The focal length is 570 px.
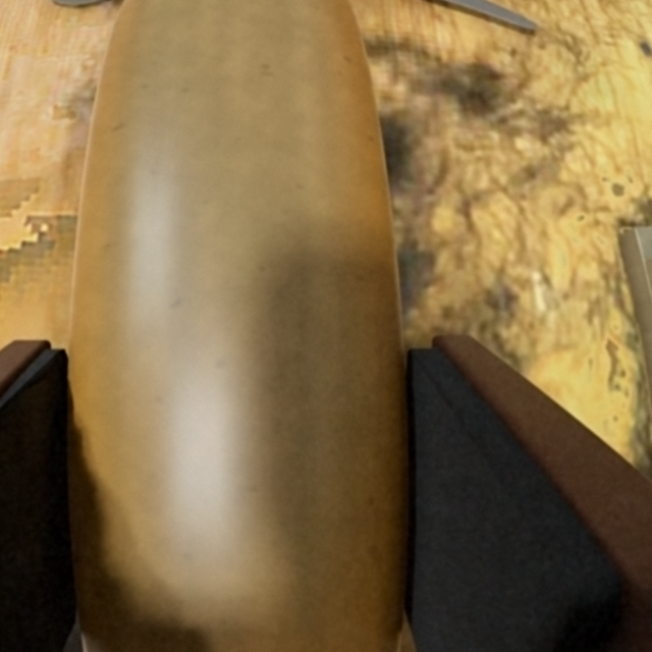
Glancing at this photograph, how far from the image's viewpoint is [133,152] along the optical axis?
50 millimetres

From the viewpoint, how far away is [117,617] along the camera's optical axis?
0.043m

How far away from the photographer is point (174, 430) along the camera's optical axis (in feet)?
0.145

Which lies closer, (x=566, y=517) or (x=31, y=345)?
(x=566, y=517)

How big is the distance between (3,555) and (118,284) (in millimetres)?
25

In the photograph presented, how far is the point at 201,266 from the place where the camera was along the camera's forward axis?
47 mm

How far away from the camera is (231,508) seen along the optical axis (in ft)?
0.143

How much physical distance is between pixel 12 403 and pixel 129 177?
0.078ft

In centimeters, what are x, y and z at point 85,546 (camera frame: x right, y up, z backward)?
(-2.1, -2.0, -4.5)

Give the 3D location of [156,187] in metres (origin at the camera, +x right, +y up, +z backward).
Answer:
(-0.015, 0.013, -0.049)

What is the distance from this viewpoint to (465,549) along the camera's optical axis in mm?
38

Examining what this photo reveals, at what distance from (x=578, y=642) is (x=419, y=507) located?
27 millimetres

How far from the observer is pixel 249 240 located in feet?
0.158

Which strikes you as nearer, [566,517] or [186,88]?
[566,517]

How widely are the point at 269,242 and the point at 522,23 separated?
5.18 inches

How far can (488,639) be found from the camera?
32 mm
